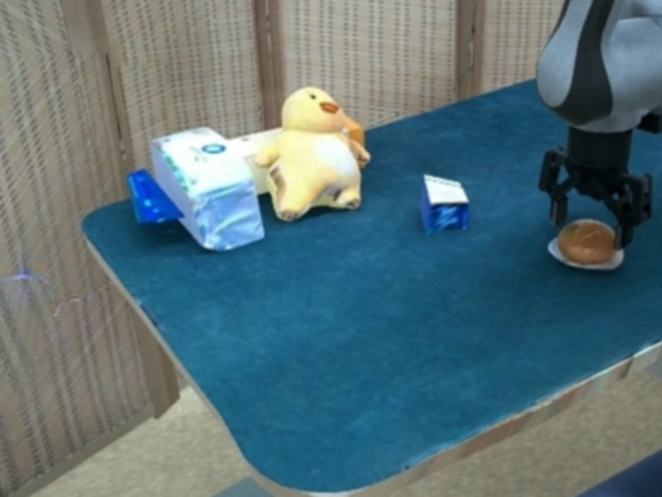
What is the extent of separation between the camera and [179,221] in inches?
51.45

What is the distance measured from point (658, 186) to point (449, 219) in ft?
1.091

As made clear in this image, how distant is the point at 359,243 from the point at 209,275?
21.3 centimetres

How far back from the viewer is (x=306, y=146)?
1267 millimetres

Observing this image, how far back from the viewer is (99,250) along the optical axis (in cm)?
124.7

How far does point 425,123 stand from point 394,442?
80.7cm

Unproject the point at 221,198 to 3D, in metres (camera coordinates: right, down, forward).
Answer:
(-0.150, -0.068, 1.195)

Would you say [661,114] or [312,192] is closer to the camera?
[661,114]

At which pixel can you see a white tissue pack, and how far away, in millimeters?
[189, 159], 1244 millimeters

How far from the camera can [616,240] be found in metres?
1.106

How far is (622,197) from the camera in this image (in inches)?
43.12

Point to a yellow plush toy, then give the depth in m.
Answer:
(296,168), 1.265 m

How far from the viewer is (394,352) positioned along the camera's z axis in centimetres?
100.9

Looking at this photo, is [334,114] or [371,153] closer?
[334,114]

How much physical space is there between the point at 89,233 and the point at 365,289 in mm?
443

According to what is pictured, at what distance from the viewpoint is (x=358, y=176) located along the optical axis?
1302mm

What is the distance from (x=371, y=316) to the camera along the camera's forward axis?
1072 millimetres

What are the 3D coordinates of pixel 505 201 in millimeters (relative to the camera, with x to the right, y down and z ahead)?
(256, -68, 1302)

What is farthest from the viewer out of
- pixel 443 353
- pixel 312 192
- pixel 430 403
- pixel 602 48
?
pixel 312 192
